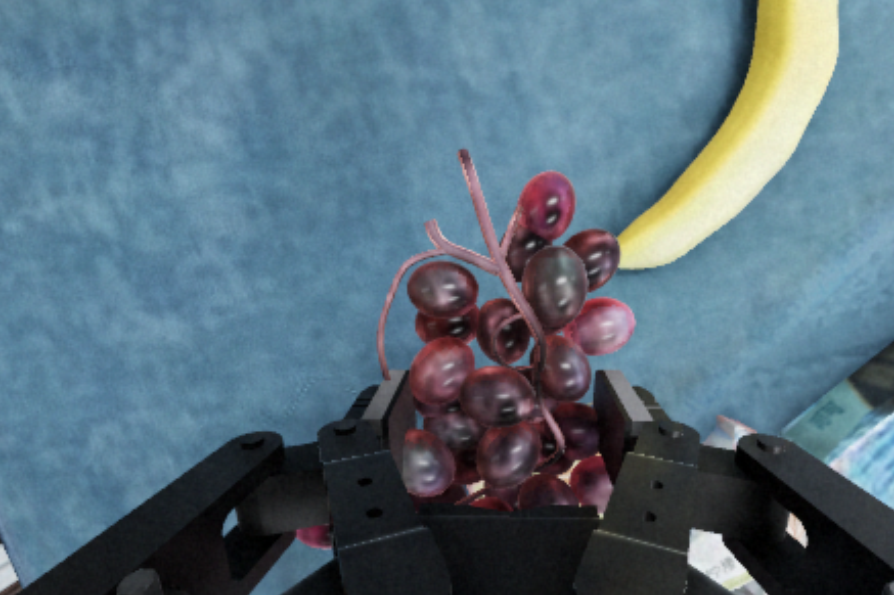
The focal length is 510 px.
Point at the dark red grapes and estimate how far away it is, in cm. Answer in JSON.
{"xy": [506, 450], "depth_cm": 13.4}
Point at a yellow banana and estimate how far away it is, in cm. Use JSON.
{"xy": [739, 172], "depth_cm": 25.6}
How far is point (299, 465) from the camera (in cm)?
10.9
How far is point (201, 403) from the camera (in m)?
0.331
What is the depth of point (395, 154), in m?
0.299
